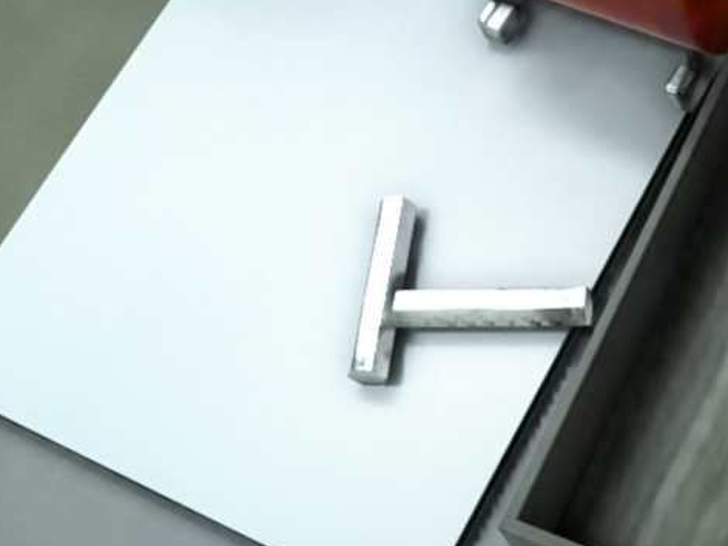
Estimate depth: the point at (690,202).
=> 47 centimetres
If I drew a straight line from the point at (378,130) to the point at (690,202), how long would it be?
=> 11 centimetres
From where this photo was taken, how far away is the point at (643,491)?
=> 44 centimetres
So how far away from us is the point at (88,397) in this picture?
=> 51 centimetres
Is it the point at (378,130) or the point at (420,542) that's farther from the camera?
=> the point at (378,130)
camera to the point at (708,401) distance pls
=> 45 centimetres
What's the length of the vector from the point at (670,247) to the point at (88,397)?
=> 19 centimetres
